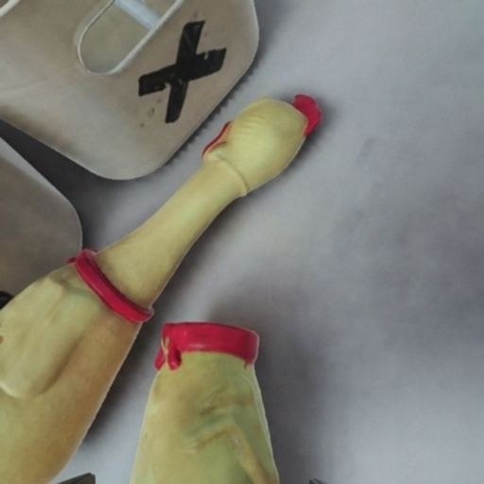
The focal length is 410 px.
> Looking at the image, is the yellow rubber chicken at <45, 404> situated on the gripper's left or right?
Left
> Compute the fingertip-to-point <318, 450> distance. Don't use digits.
Nine centimetres
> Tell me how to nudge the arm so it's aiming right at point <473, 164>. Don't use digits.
Fifteen centimetres to the right, nine centimetres up
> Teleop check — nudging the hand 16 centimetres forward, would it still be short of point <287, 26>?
Yes
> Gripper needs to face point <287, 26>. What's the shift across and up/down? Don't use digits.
Five centimetres to the right, seventeen centimetres up
